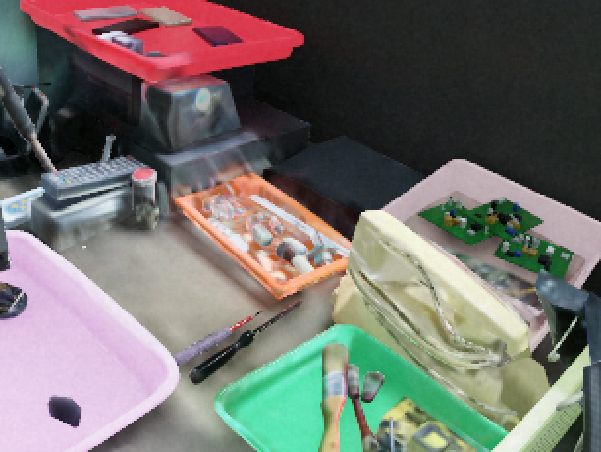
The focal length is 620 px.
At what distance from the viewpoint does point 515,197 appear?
0.76m

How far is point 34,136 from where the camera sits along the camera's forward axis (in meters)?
0.69

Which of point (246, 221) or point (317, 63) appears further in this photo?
point (317, 63)

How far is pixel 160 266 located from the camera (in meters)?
0.69

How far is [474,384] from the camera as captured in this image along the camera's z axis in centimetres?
54.4

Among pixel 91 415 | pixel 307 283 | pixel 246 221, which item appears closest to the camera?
pixel 91 415

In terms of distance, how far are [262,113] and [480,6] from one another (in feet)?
1.18

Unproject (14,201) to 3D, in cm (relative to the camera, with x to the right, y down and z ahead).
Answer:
(-35.3, -3.0, 71.4)

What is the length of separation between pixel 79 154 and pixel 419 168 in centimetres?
50.9

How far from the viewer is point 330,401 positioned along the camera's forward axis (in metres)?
0.54

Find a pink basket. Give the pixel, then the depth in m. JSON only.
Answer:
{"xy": [570, 226], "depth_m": 0.718}

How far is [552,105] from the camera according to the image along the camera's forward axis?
0.73 m

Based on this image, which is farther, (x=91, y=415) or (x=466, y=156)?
(x=466, y=156)

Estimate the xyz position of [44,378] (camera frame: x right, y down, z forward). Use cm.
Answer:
(-23.0, 14.1, 52.0)

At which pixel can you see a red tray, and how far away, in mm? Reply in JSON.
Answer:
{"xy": [270, 46], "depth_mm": 804}

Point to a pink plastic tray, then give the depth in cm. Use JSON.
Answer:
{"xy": [6, 445], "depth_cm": 45.1}

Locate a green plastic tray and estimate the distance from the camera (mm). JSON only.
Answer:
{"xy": [293, 435], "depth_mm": 514}

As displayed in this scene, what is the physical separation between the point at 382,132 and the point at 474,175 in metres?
0.18

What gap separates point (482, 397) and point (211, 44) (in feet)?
1.96

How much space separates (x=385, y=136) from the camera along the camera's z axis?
925 millimetres

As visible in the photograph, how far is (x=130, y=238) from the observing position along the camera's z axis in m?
0.73
